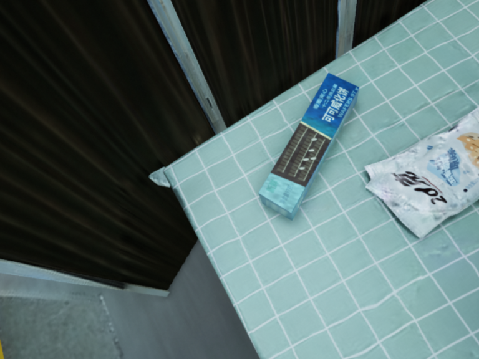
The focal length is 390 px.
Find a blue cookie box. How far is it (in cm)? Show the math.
Pixel: (313, 140)
Opposite edges: (273, 209), (344, 79)
Span in pixels = sqrt((344 - 273)^2 + (209 - 79)^2) = 148 px
True span ≈ 20.7 cm
Depth = focal length * true span / span in pixels = 390 * 20.7 / 148 = 54.5 cm
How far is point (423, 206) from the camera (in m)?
0.479
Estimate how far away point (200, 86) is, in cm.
91.8
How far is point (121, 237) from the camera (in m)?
0.898
